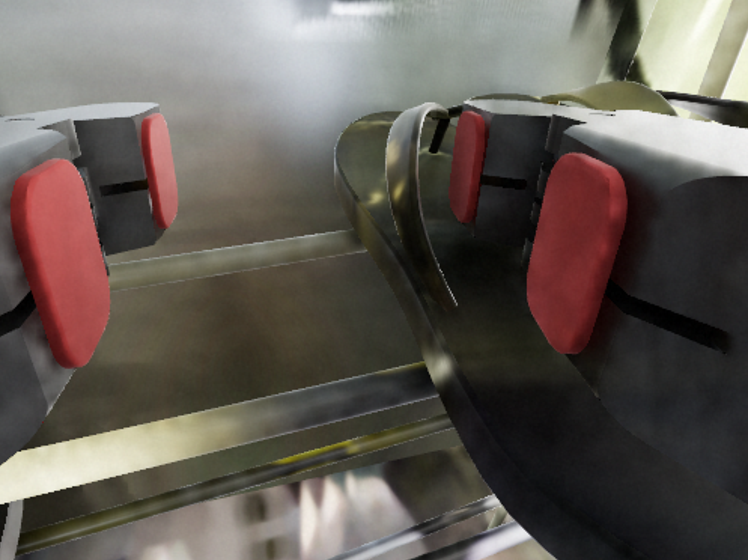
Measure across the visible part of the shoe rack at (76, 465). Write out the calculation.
Physical span ≈ 1.2 cm
Edge pixels: (168, 418), (178, 460)
Span in pixels = √((178 - 168)² + (460 - 418)²) = 43 px
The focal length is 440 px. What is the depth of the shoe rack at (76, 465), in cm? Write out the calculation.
Depth = focal length × physical span / span in pixels = 440 × 1.2 / 43 = 12.3 cm
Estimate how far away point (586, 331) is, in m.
0.074
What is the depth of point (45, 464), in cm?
11.3
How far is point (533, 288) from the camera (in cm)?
9.4
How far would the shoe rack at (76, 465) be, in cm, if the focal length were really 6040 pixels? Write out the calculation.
Depth = focal length × physical span / span in pixels = 6040 × 1.2 / 43 = 168.6 cm
